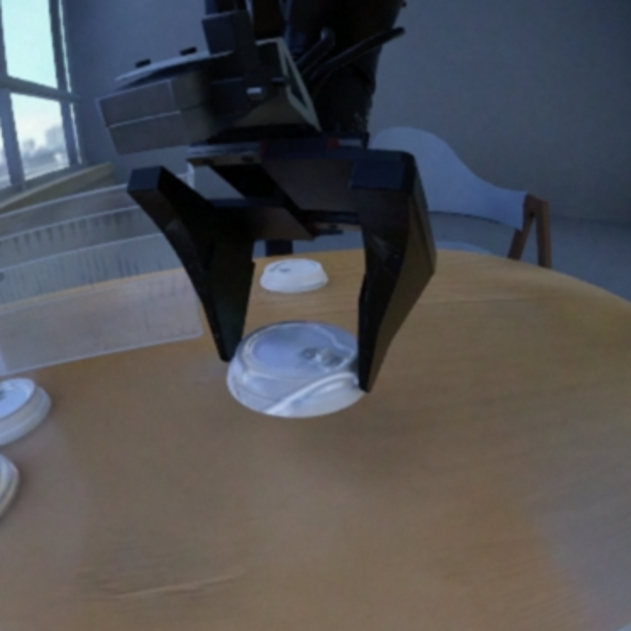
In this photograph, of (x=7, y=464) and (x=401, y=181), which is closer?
(x=401, y=181)

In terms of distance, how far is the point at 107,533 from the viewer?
0.208m

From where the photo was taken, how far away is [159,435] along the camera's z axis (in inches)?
11.35

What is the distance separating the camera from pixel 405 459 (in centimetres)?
26.4

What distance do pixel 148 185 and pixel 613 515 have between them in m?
0.302

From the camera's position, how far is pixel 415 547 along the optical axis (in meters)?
0.203

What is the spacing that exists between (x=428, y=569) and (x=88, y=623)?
16.5 cm

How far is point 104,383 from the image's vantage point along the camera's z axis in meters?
0.355

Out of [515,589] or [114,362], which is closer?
[515,589]

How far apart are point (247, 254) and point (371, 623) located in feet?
0.700

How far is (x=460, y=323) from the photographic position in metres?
0.445

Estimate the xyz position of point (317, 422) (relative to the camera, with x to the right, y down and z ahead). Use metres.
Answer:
(0.001, 0.071, 0.300)

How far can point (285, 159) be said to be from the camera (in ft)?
0.567

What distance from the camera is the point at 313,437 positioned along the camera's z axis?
0.936 feet

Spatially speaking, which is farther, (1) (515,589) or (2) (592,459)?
(2) (592,459)

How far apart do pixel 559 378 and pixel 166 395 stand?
322mm

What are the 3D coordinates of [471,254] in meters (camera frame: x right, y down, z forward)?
(0.238, -0.100, 0.683)
